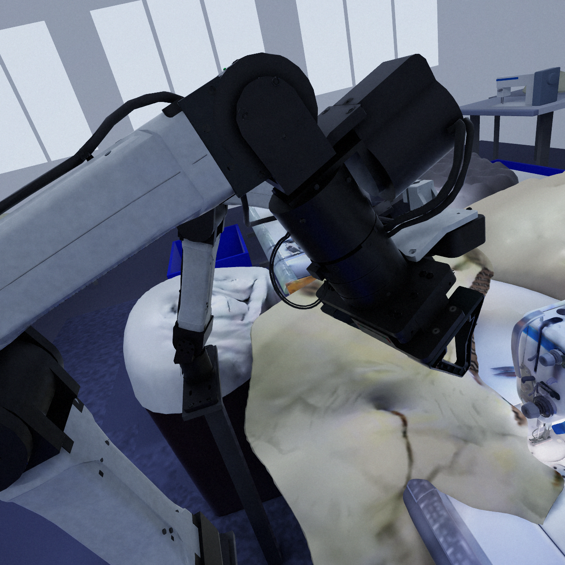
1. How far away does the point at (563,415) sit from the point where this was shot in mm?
About 434 millimeters
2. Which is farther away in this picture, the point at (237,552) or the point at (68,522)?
The point at (237,552)
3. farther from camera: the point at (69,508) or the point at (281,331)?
The point at (281,331)
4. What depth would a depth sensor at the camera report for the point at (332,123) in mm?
About 223 millimeters
